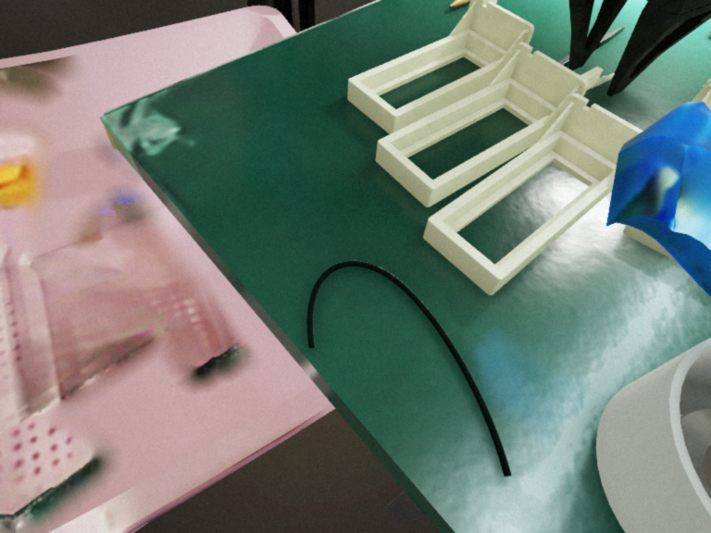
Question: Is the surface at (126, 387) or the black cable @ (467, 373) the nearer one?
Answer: the black cable @ (467, 373)

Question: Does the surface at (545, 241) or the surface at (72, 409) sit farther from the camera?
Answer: the surface at (72, 409)

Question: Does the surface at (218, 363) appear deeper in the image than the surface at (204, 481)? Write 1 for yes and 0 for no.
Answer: 1

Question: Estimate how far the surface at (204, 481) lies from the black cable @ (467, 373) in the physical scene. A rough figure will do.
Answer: 24 cm

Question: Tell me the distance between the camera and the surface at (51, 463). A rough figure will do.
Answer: 60 cm

